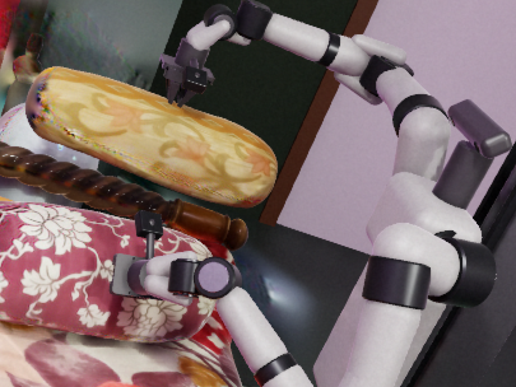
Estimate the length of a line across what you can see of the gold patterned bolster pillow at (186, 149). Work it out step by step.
True size ~ 50.4 cm
Edges: (28, 93), (275, 181)
Apparent size = sqrt((275 - 28)**2 + (181 - 93)**2) = 262 px
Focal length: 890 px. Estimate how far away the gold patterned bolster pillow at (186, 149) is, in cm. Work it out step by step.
Depth = focal length * true size / apparent size = 890 * 50.4 / 262 = 171.2 cm
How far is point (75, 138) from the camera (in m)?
1.652
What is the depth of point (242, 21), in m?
1.653
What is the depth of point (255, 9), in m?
1.638
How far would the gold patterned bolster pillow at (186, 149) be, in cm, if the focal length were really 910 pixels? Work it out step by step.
Depth = focal length * true size / apparent size = 910 * 50.4 / 262 = 175.1 cm
